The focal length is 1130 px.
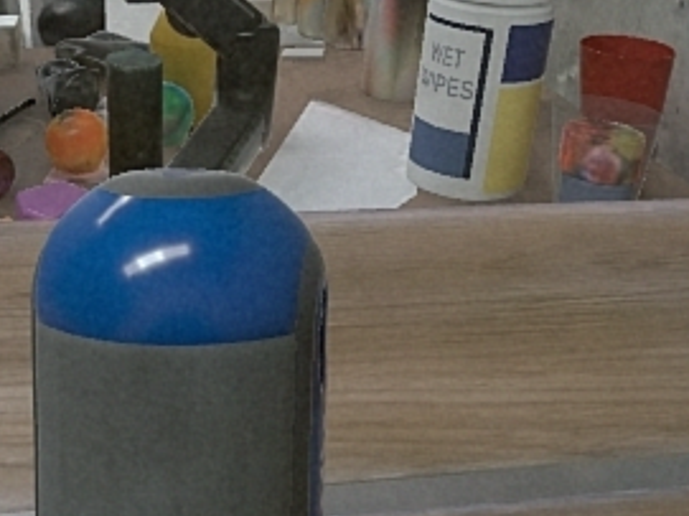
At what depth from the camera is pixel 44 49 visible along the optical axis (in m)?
1.310

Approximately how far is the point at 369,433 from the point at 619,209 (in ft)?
0.986

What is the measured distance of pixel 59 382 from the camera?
4.60 inches

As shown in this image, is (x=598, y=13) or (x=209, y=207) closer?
(x=209, y=207)

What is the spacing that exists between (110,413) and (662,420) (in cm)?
42.3

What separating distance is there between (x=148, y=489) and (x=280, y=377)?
18mm

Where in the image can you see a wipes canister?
[489,57]

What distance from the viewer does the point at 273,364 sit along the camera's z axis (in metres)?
0.117

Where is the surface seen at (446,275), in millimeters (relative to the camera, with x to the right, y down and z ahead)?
(52, 9, 606)

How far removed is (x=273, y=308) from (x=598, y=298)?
503mm

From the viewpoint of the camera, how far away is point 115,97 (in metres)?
0.661

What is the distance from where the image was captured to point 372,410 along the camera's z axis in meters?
0.486

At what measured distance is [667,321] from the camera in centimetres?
58.5

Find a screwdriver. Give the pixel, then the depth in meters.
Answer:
(209, 504), 0.116 meters

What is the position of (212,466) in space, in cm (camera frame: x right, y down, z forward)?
(-1.4, 2.1, 11.5)

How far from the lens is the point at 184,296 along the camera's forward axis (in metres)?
0.112

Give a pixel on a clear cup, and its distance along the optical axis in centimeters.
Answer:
(580, 179), 95.7 centimeters

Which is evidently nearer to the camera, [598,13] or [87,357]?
[87,357]

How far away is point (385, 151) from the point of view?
1097 millimetres
